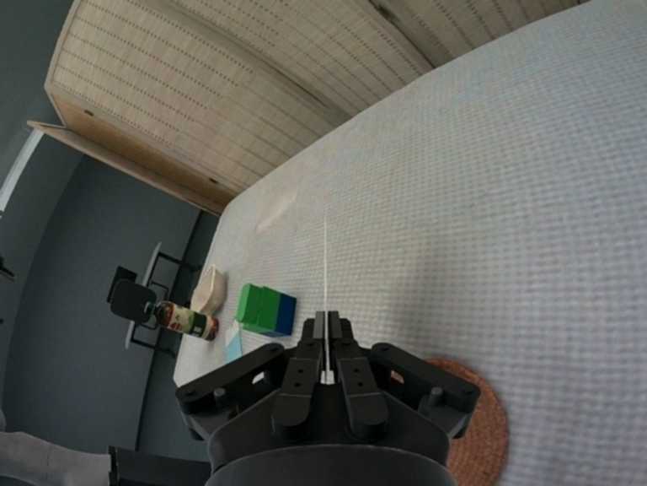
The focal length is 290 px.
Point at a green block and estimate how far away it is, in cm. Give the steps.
Position in the image: (260, 314)
Endpoints: (238, 305), (277, 312)
Span in pixels = √((277 - 238)² + (312 - 305)²) = 40 px
Real span ≈ 6.1 cm
Distance = focal length × real span / span in pixels = 290 × 6.1 / 40 = 44.2 cm
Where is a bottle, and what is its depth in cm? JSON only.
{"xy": [202, 330], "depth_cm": 66.8}
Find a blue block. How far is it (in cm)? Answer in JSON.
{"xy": [285, 327], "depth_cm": 44.1}
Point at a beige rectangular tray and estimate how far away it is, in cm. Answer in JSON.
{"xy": [212, 287], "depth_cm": 71.8}
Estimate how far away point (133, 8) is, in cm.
61.5
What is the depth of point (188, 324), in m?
0.65
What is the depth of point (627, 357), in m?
0.12
